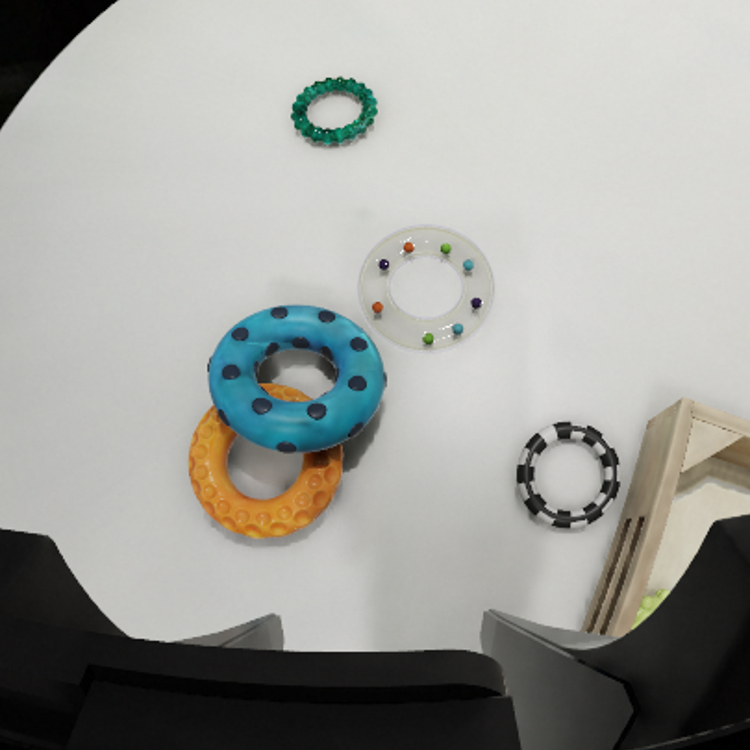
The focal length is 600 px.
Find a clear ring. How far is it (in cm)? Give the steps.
Location: (423, 245)
Edges: (357, 288), (495, 288)
Size in pixels = 495 - 357 = 138 px
Actual size ~ 8.1 cm
Distance = focal length * actual size / size in pixels = 600 * 8.1 / 138 = 35.2 cm
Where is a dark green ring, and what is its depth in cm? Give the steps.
Location: (343, 132)
Edges: (292, 110), (377, 110)
Size in pixels = 377 - 292 = 85 px
Actual size ~ 6.2 cm
Distance = focal length * actual size / size in pixels = 600 * 6.2 / 85 = 43.8 cm
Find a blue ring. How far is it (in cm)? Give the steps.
Location: (360, 397)
Edges: (215, 405), (377, 351)
Size in pixels = sqrt((377 - 215)**2 + (405 - 351)**2) = 171 px
Actual size ~ 9.2 cm
Distance = focal length * actual size / size in pixels = 600 * 9.2 / 171 = 32.3 cm
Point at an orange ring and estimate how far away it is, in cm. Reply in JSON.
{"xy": [213, 482], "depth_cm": 31.2}
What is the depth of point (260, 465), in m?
0.338
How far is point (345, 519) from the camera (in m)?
0.320
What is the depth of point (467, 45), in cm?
45.2
